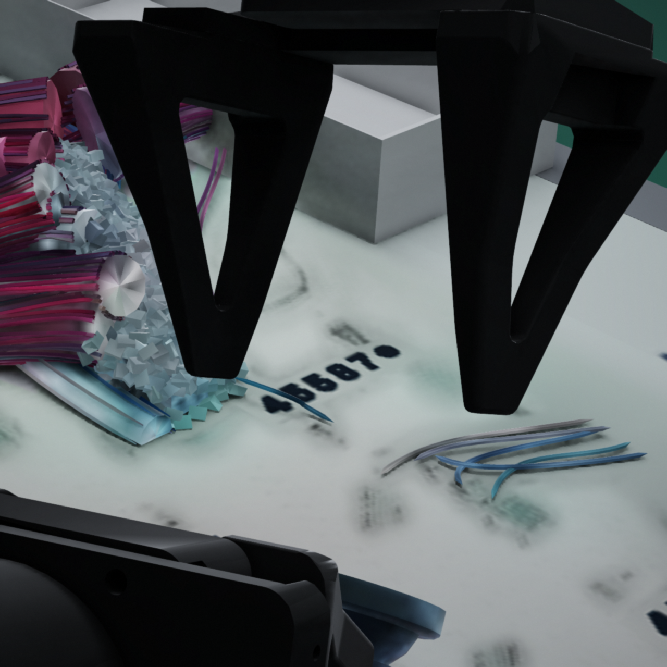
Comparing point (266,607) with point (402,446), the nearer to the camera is point (266,607).
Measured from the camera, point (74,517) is 36.9 centimeters away.
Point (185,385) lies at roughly 82.7 centimeters from the camera.
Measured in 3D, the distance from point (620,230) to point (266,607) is 70.0 centimeters.
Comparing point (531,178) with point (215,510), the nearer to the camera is point (215,510).
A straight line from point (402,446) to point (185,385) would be 8.5 centimeters long.
